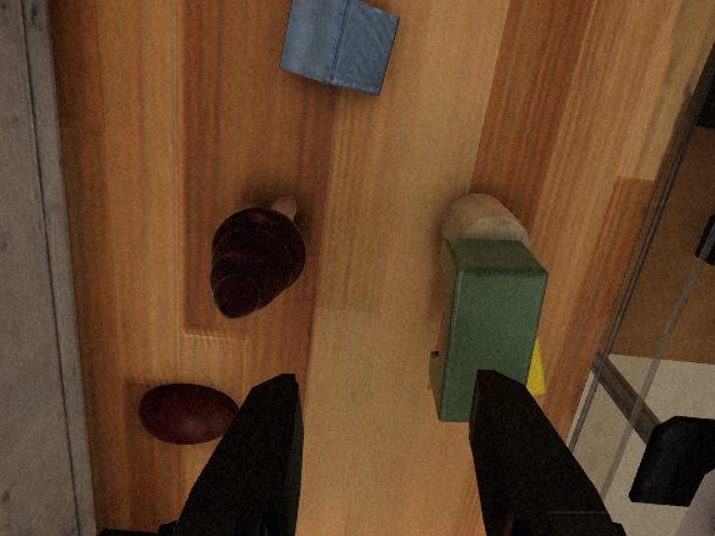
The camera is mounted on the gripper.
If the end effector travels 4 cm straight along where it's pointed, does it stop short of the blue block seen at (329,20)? Yep
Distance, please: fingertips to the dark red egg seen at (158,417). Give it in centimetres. 15.1 cm
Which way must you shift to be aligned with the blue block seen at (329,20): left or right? Left
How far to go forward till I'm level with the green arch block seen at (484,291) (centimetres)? 3.8 cm
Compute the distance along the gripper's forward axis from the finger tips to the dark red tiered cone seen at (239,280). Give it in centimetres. 2.9 cm
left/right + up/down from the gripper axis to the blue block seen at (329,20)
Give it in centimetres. 1.8 cm to the left / 8.0 cm up
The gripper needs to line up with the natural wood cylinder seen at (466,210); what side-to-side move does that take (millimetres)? 33 mm to the right
